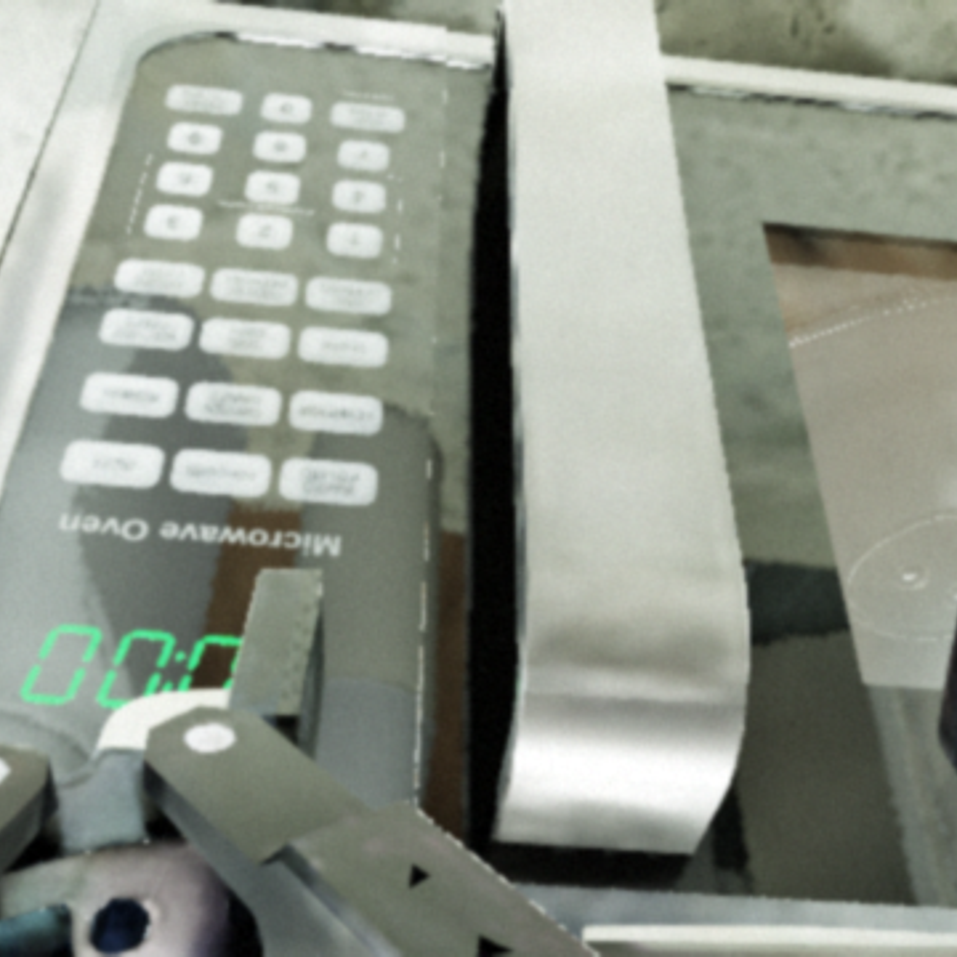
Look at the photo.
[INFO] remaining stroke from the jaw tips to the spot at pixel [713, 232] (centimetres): 13.4
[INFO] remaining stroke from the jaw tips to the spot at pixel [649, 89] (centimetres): 10.7
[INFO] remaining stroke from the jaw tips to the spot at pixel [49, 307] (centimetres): 9.3
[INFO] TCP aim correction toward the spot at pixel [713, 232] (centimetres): 3.9 to the right / 3.0 up
